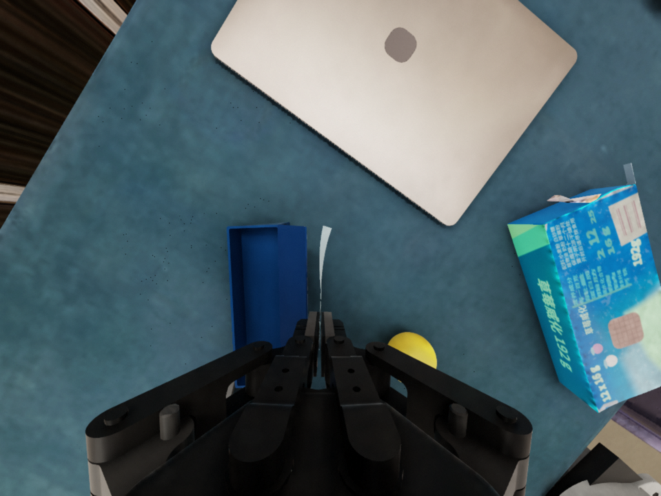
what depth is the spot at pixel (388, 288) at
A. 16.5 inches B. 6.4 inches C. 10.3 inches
C. 10.3 inches
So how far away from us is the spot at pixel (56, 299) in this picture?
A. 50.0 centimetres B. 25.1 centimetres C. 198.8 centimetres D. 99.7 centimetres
B. 25.1 centimetres
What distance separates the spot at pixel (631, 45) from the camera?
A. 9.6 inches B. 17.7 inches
A. 9.6 inches
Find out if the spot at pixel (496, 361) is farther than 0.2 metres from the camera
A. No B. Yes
B. Yes
